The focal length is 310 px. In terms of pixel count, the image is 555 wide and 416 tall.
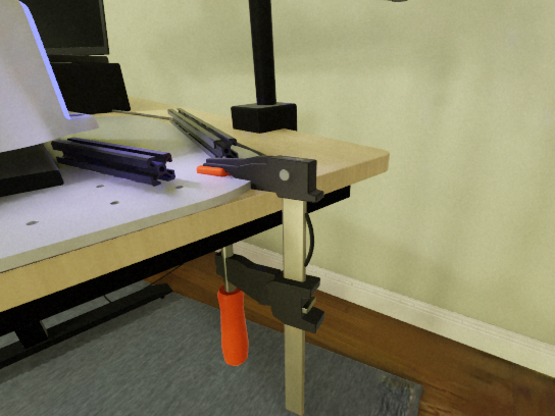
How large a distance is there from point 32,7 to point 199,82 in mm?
742

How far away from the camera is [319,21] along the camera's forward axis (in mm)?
1059

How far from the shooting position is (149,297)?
1.419 metres

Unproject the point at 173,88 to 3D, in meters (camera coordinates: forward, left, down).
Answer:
(1.612, 0.505, -0.598)

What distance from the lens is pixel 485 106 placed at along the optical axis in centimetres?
85.4

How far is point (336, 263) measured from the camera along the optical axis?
1406 mm

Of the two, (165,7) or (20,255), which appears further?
(165,7)

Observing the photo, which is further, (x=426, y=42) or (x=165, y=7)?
(x=165, y=7)

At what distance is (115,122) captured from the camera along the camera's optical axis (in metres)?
0.490

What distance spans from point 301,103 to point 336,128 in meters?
0.176

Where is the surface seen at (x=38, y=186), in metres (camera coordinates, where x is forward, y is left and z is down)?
(0.225, 0.160, -0.014)

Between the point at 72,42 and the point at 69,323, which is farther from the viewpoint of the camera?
the point at 69,323

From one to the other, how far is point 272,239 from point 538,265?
1105 millimetres

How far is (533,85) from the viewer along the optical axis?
30.43 inches

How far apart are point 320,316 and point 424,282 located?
1107 mm

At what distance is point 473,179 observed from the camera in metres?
0.937

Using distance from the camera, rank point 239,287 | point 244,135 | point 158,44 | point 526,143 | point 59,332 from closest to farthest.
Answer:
1. point 239,287
2. point 244,135
3. point 526,143
4. point 59,332
5. point 158,44

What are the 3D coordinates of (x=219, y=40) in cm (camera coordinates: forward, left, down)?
(133.7, 23.1, -70.2)

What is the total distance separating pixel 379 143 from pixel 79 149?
0.998m

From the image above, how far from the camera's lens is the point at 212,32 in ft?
4.408

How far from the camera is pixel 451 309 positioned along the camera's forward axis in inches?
44.96

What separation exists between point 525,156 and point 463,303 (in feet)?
1.924

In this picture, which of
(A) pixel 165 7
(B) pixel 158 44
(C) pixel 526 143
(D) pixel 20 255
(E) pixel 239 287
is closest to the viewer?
(D) pixel 20 255
